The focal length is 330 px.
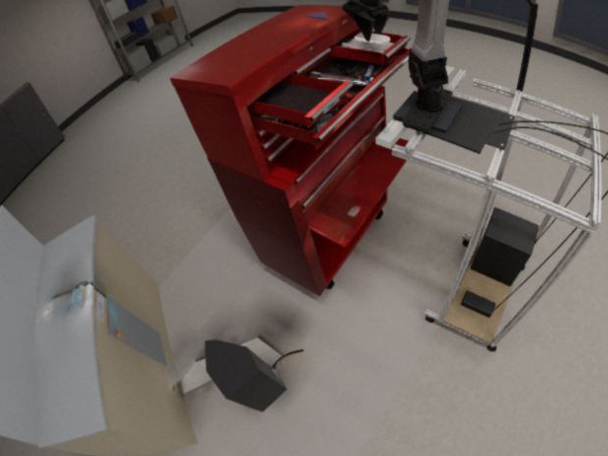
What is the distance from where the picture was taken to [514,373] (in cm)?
107.4

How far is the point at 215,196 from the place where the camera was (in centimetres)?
203.8

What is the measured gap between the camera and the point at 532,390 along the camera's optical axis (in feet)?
3.31

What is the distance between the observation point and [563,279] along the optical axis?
48.97 inches

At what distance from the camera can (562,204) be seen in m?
1.49

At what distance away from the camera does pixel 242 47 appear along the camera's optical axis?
2.706 feet

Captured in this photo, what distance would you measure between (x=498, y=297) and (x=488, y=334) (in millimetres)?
176

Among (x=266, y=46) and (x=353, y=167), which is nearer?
(x=266, y=46)

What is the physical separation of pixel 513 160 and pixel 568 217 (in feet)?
4.91

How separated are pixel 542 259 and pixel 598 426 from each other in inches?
34.31

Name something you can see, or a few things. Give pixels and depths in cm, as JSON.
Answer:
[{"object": "open bottom red drawer", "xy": [376, 178], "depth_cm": 112.9}]

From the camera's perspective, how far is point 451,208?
1636 millimetres

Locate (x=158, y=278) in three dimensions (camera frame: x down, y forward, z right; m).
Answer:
(0.287, 1.733, -0.822)

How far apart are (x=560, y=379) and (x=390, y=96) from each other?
2.21 meters

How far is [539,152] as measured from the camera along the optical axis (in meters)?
1.75

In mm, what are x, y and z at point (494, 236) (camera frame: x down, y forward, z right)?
(34, 1099, 715)

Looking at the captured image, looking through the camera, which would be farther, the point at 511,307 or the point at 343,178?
the point at 511,307

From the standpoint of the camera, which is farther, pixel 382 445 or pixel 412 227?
pixel 412 227
